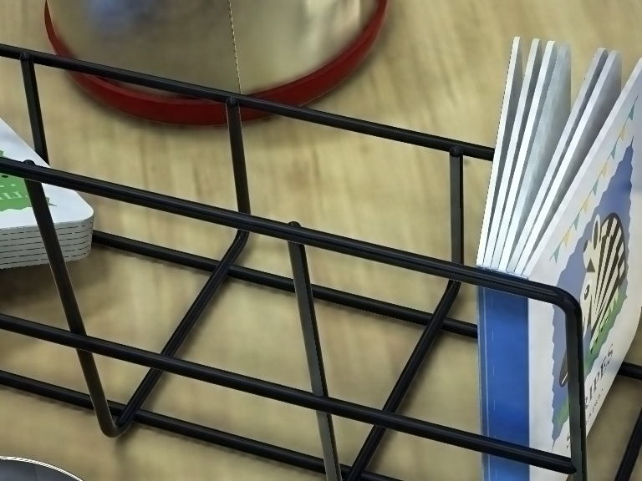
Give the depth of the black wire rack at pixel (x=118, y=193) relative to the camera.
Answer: 18.4in
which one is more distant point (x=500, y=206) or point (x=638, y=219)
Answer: Point (x=638, y=219)
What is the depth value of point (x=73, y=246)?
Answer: 22.9in
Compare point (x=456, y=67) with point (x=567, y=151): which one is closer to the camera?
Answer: Point (x=567, y=151)
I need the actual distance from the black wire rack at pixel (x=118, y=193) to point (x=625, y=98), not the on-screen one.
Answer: 4.9in
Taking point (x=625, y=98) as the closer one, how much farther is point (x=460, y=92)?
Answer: 6.6in
